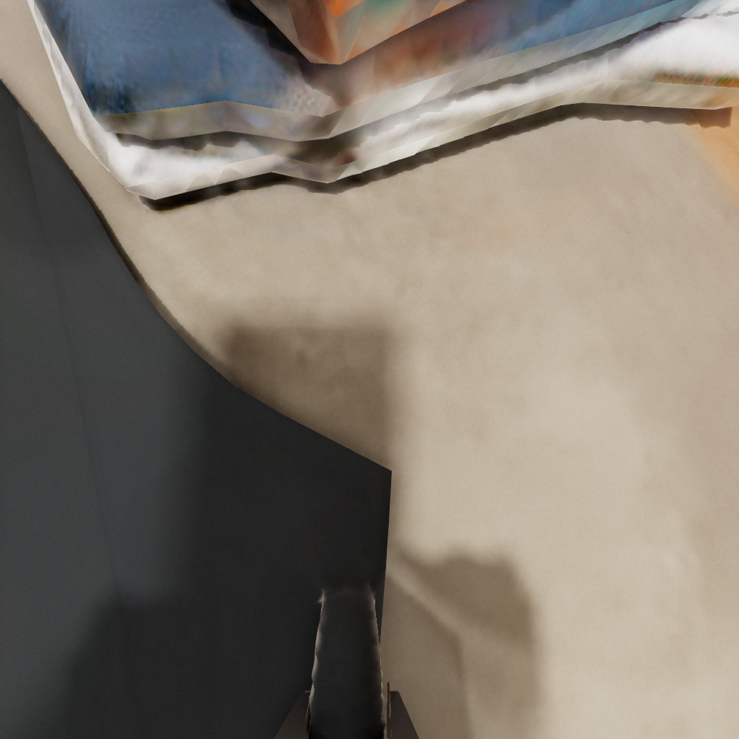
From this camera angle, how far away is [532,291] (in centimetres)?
14.9

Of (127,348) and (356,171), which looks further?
(356,171)

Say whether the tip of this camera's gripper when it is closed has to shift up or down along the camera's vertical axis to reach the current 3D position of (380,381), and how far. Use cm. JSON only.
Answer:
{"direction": "up", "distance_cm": 4.7}

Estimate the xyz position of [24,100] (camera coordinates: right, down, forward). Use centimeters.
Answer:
(-9.3, -7.3, 14.0)

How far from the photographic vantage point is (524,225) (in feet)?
0.510

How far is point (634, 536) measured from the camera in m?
0.133

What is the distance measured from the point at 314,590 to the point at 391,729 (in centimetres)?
2.3

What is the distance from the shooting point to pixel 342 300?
0.139m

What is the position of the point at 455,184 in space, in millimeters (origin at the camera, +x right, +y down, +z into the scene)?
(26, -56, 156)

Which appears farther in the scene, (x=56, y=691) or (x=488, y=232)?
(x=488, y=232)

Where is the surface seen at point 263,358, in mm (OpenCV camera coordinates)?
(-27, -3, 131)

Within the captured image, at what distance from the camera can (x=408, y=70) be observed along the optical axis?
4.18 inches

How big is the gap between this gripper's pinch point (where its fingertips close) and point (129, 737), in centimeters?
4.7

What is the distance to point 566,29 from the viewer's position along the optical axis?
119 mm

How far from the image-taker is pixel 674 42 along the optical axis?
14.3 centimetres

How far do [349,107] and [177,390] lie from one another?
2.73 inches

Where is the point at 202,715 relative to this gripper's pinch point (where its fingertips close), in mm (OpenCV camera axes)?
(-26, 11, 12)

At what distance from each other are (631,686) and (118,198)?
0.577ft

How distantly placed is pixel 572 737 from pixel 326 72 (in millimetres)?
151

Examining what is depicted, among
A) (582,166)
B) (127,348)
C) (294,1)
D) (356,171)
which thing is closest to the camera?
(294,1)

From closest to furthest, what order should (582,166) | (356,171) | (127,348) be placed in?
1. (127,348)
2. (356,171)
3. (582,166)

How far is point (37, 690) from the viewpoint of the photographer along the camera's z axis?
0.318ft

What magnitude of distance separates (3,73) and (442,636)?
0.185 metres

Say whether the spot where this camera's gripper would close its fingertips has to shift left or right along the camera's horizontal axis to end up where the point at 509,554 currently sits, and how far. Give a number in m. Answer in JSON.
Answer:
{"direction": "right", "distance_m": 0.037}

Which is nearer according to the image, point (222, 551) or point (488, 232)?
point (222, 551)

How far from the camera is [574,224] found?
159 millimetres

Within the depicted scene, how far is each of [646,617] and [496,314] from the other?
85 millimetres
